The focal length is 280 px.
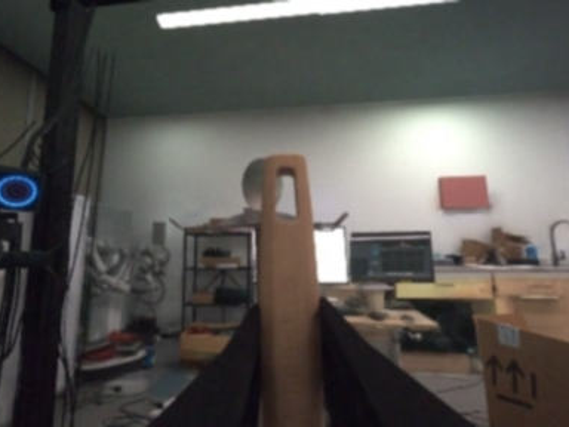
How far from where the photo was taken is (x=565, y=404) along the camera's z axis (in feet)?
3.788

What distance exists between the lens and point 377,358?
68 millimetres

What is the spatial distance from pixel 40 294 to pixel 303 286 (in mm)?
1196

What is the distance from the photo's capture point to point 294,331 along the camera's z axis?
98mm

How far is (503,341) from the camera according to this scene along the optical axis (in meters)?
1.383

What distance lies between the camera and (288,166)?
109mm

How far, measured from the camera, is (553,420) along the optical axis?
3.918 ft

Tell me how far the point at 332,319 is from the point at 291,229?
34mm

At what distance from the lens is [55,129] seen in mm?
993

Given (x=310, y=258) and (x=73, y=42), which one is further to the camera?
(x=73, y=42)

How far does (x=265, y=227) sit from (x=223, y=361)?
49 mm

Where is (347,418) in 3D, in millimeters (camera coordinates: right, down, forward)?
(18, 62, 85)

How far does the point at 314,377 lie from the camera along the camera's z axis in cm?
9.8

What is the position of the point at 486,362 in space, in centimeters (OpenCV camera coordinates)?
(99.4, 74.1, 146.3)

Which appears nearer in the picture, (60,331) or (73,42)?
(60,331)

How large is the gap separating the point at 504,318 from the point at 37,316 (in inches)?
84.14

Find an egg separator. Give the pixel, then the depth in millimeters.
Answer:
[294,369], 97 millimeters

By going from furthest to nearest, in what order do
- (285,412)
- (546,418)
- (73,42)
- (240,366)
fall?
(546,418), (73,42), (285,412), (240,366)
